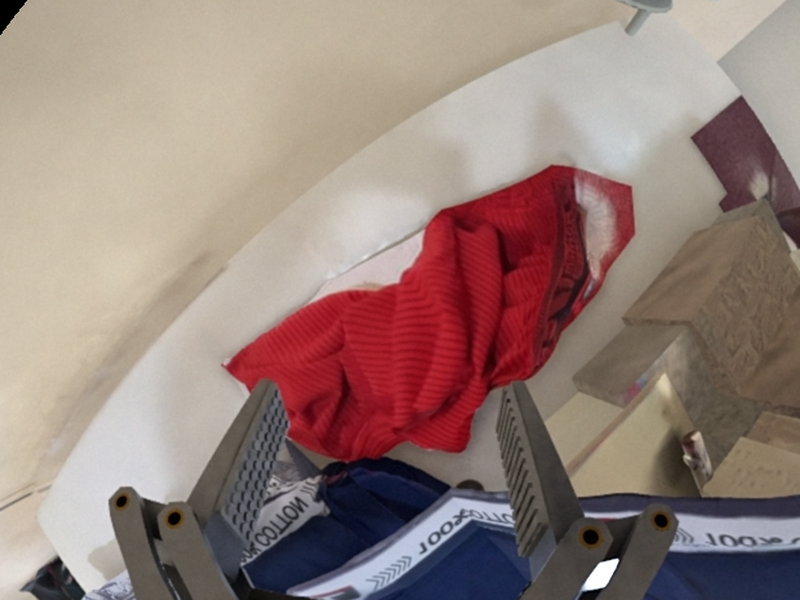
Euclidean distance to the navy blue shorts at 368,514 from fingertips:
14 centimetres
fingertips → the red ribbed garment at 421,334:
10 centimetres
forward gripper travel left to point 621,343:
10 centimetres
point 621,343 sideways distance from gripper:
right by 16 centimetres
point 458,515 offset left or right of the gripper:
right by 4 centimetres
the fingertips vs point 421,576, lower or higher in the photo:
higher
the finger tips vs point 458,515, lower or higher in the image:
higher
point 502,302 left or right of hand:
right
